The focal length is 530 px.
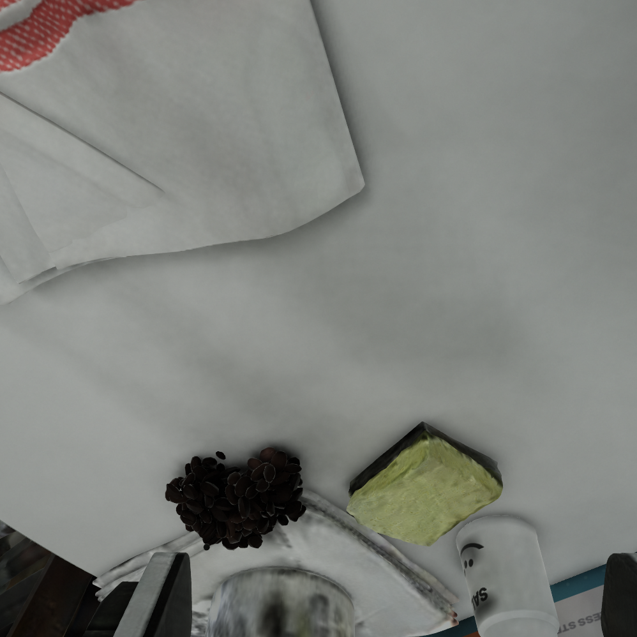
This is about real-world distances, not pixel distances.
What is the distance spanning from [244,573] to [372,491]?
113mm

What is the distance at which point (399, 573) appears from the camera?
308mm

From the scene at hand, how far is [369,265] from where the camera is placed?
8.08 inches

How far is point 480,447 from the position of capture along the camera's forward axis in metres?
0.263

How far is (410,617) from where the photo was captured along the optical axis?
1.106 feet

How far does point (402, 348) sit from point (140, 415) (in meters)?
0.132

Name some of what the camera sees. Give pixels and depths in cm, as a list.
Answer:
- small white bottle [496,604]: 26.0 cm
- yellow sponge [422,482]: 24.4 cm

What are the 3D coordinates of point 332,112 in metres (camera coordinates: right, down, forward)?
(0.004, -0.062, 0.160)

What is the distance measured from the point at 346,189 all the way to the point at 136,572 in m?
0.287

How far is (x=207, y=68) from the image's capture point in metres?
0.142

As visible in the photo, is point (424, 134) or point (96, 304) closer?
point (424, 134)

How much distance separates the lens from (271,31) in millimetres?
147

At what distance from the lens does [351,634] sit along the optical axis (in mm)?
309

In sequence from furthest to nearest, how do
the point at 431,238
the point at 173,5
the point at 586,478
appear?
1. the point at 586,478
2. the point at 431,238
3. the point at 173,5

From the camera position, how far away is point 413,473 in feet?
0.789

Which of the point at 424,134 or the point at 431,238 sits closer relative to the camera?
the point at 424,134

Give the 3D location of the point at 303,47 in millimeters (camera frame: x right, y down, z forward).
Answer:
(-4, -78, 152)

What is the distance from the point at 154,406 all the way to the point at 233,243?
10.0 cm
